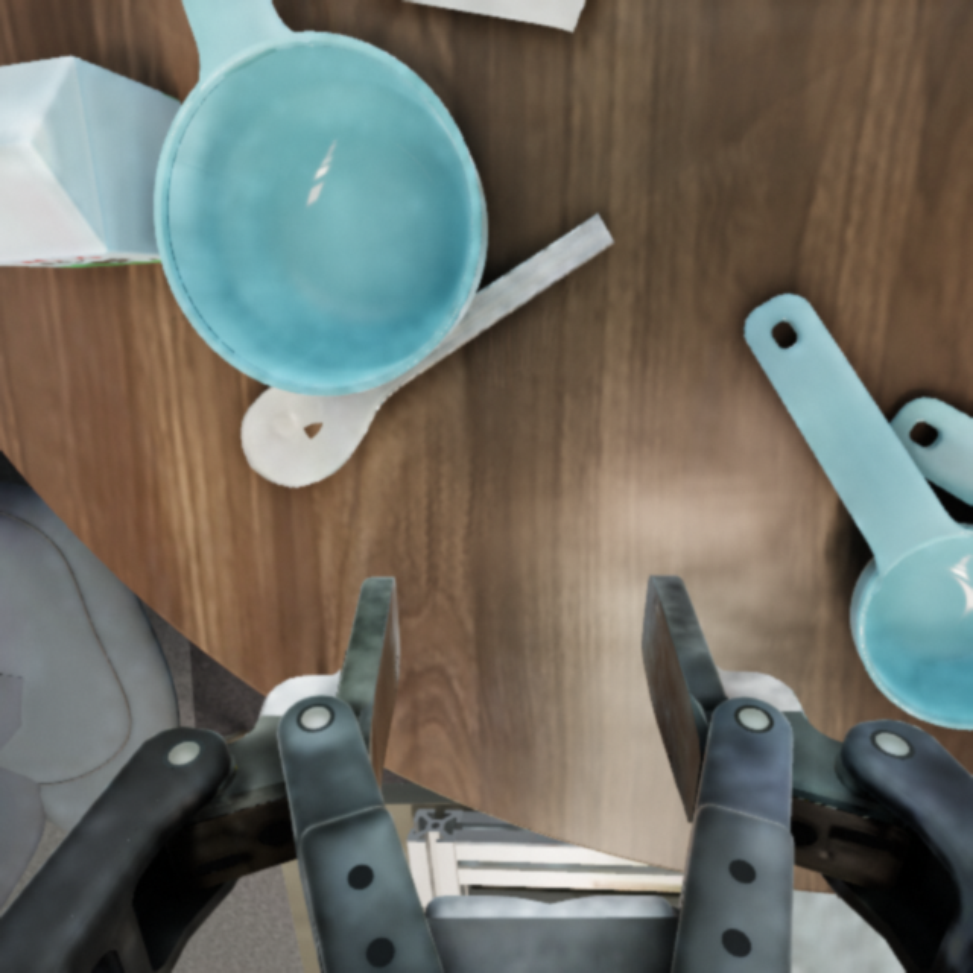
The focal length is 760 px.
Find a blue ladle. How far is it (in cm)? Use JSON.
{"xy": [345, 199], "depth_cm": 25.2}
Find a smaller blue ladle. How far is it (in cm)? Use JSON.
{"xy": [900, 599], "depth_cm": 25.8}
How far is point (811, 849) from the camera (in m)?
0.114
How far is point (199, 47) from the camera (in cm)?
19.6
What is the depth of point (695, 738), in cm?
11.9
